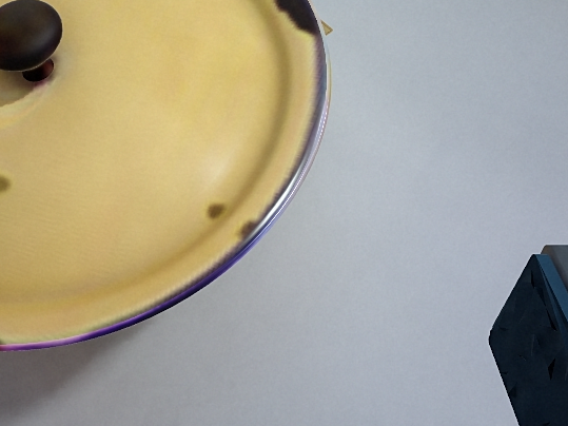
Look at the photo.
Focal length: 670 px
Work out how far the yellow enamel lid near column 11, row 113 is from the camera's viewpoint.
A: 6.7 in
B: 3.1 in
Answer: A
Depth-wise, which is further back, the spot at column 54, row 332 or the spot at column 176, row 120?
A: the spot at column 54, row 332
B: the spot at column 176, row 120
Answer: B
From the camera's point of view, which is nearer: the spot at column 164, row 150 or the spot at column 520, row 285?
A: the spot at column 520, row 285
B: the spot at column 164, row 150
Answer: A
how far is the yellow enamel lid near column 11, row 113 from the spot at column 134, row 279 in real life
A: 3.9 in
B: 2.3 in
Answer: B
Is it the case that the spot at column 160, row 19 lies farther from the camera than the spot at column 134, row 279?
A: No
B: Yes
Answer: B
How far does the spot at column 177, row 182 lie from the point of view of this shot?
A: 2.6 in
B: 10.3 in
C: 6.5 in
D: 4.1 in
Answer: C
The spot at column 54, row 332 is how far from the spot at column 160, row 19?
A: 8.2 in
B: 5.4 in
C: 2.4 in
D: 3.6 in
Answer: D
